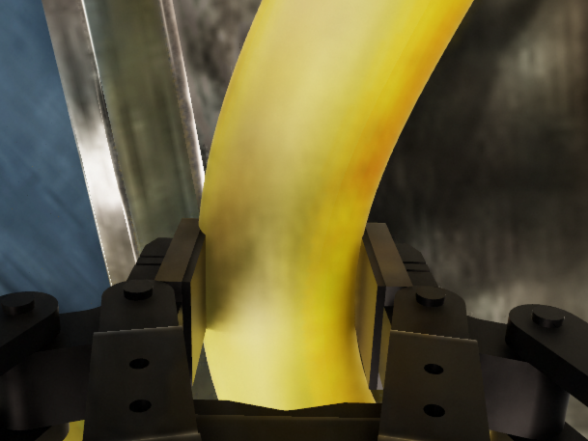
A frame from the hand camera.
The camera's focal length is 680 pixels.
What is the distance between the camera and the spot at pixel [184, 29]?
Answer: 17.2 centimeters
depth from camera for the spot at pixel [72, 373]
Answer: 10.9 centimeters
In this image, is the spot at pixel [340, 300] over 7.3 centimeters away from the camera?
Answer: yes
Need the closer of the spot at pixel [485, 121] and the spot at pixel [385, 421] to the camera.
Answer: the spot at pixel [385, 421]
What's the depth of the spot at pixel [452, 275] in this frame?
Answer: 17.6 centimeters
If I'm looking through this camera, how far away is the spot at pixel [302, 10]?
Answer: 12.1 centimeters
